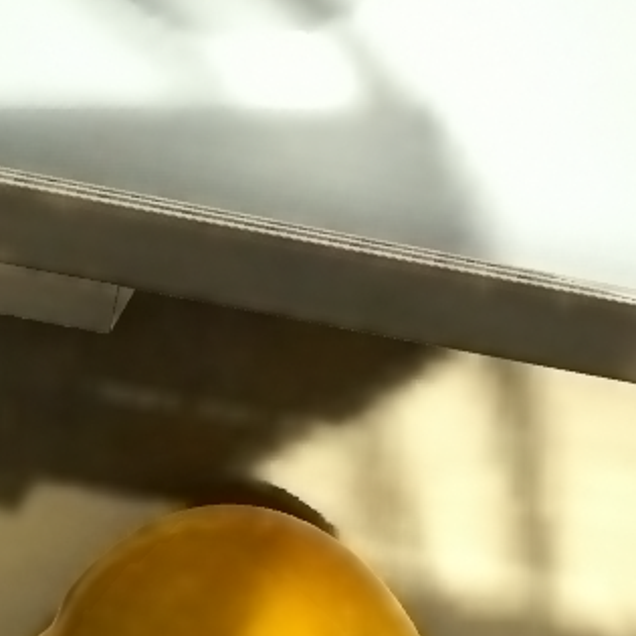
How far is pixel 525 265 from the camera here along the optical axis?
0.16 metres

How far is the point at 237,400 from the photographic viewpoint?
0.16 meters

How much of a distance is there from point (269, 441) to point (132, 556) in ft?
0.13

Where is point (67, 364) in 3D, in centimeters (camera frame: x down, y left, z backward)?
(0.7, 4.1, -15.2)

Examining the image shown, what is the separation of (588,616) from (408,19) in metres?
0.10

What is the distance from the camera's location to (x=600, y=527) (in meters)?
0.17

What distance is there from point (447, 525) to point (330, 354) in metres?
0.04

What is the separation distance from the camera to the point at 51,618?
0.16m

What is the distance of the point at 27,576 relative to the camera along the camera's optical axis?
156mm

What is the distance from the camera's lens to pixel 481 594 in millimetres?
166

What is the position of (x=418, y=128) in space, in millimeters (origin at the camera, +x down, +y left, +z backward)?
(-31, -16, -158)

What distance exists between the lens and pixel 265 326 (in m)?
0.15

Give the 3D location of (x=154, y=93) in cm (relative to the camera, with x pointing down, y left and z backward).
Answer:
(-3.7, 2.7, -15.2)

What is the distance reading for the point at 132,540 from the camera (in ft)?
0.42

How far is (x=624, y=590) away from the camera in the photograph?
169 millimetres
